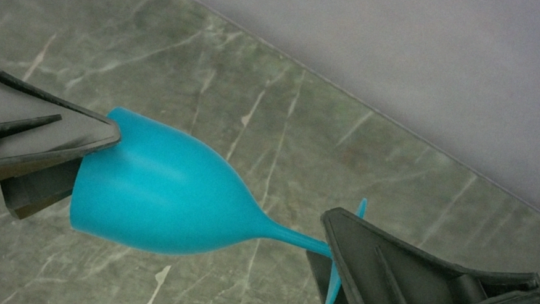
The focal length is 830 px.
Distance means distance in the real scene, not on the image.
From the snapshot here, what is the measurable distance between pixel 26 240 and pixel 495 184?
0.555 m

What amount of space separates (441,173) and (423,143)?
0.137 ft

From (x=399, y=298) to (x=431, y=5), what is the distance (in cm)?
38.7

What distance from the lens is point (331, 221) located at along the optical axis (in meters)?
0.475

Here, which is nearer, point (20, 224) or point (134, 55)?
point (20, 224)

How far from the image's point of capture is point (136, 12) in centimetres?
90.8

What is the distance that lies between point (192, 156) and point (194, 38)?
44.6 cm

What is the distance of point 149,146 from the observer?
0.492 meters

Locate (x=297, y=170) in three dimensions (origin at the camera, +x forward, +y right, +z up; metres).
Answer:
(0.922, 0.031, -0.020)

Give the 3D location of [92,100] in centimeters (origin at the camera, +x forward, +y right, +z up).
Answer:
(87.0, -18.7, 5.4)

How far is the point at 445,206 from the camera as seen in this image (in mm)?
969

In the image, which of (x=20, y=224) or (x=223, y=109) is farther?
(x=223, y=109)

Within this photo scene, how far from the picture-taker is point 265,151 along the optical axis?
3.004 ft

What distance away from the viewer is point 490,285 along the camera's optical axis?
18.37 inches

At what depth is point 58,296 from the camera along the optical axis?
2.670 feet

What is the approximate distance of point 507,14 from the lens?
722 millimetres

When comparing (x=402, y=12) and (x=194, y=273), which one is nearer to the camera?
(x=402, y=12)
